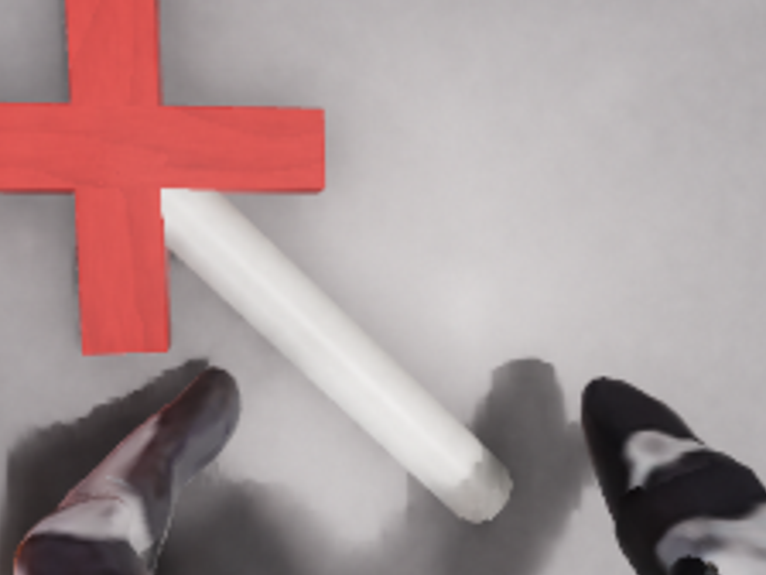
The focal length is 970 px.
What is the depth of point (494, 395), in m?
0.178
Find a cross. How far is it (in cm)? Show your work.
Pixel: (121, 189)
Edge pixels: (62, 102), (474, 523)
Apparent span = sqrt((474 - 62)^2 + (523 - 102)^2) = 589 px
Actual span ≈ 9.5 cm
Depth = focal length * actual span / apparent span = 970 * 9.5 / 589 = 15.6 cm
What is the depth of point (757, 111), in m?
0.184
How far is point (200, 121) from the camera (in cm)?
15.1
